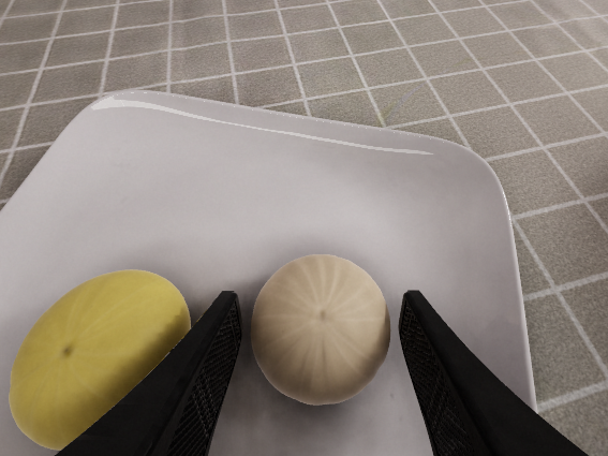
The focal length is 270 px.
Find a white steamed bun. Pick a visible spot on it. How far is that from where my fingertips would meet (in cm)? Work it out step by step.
Where the fingertips would meet: at (321, 309), depth ~ 10.5 cm
White steamed bun: at (306, 305), depth ~ 8.7 cm
Ahead = object depth - fingertip depth = 8.7 - 10.5 = -1.8 cm
Right of the fingertips ~ -0.5 cm
Down from the fingertips ~ -0.9 cm
Distance = sqrt(ahead**2 + right**2 + down**2) = sqrt((-1.8)**2 + (-0.5)**2 + (-0.9)**2) = 2.1 cm
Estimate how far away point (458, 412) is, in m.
0.06
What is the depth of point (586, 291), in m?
0.13
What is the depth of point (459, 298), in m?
0.12
